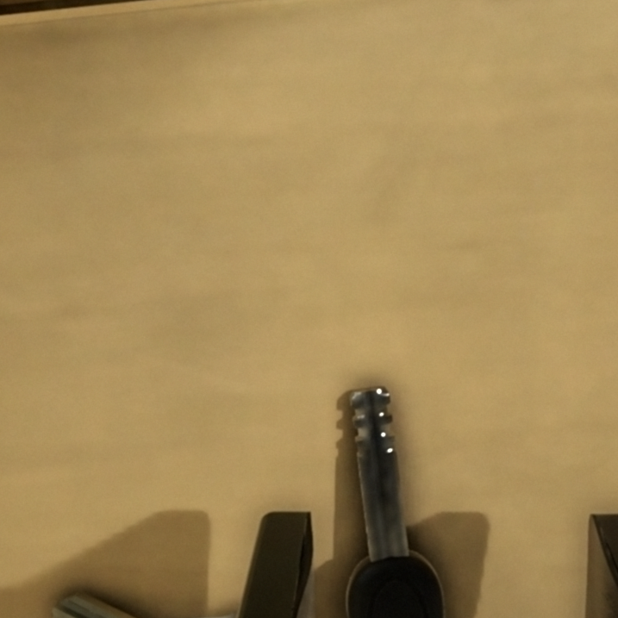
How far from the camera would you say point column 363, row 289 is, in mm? roughly 179 millimetres
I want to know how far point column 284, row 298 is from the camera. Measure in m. roughly 0.180 metres
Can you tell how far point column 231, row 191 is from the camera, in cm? roughly 17.5 centimetres
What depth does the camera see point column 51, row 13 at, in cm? roughly 17.9 centimetres
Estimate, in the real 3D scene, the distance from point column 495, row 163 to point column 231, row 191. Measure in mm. roughly 39 millimetres
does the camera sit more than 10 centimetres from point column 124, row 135 yes
